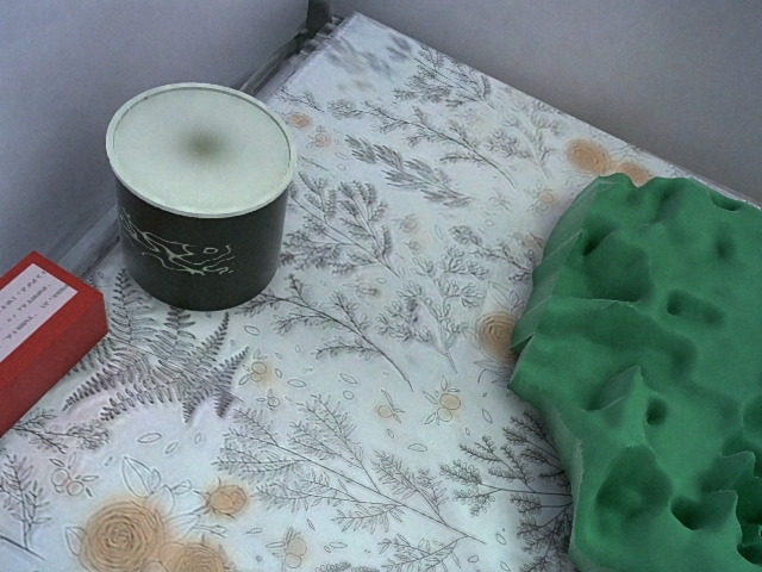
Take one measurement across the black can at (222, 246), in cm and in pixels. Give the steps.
True size ≈ 9.6 cm
Endpoints: (120, 239), (280, 251)
Size in pixels = sqrt((280 - 120)^2 + (251 - 239)^2) = 160 px
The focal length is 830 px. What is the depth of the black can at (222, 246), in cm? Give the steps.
Distance from the camera = focal length * true size / size in pixels = 830 * 9.6 / 160 = 49.8 cm
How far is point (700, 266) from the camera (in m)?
0.50
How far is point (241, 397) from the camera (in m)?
0.49
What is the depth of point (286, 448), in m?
0.47
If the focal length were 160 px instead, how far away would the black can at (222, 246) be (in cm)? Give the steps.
Distance from the camera = focal length * true size / size in pixels = 160 * 9.6 / 160 = 9.6 cm
